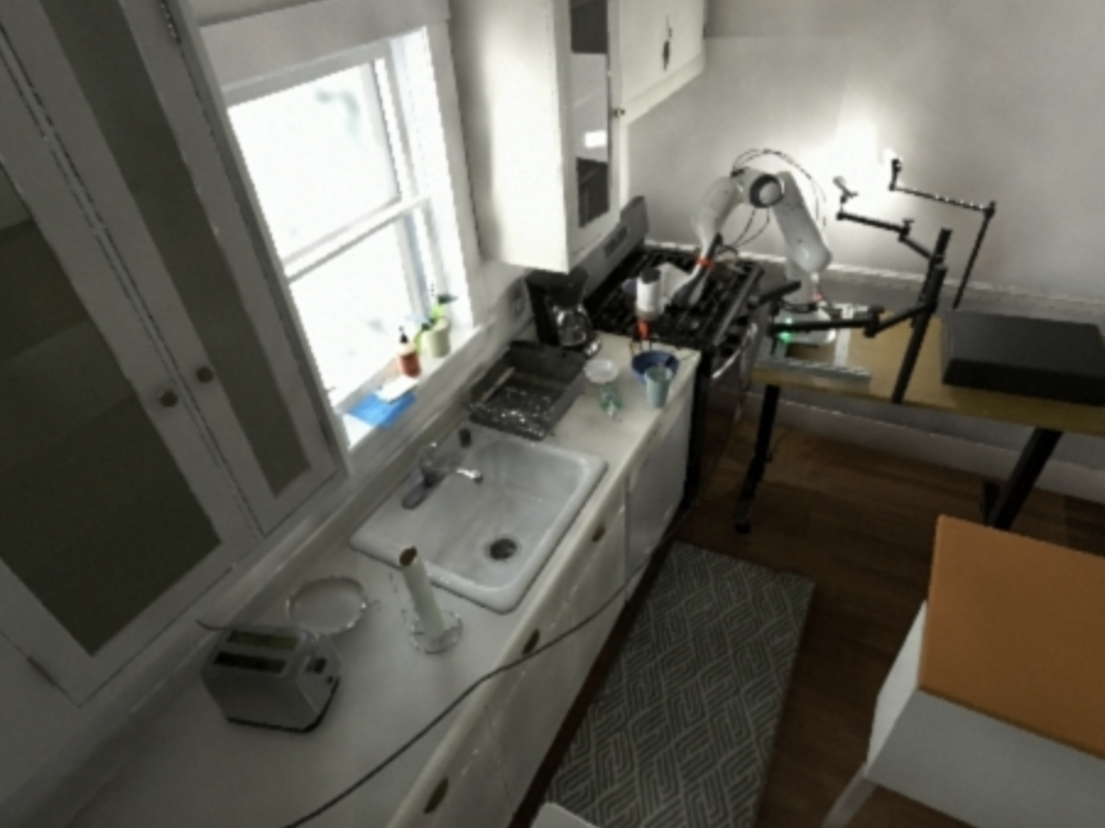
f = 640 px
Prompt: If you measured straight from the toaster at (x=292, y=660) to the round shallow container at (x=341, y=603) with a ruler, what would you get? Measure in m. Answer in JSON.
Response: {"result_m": 0.33}

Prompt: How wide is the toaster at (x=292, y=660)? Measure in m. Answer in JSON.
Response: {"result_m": 0.30}

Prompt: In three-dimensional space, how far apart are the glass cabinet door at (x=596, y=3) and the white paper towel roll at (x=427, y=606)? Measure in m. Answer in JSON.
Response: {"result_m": 1.64}

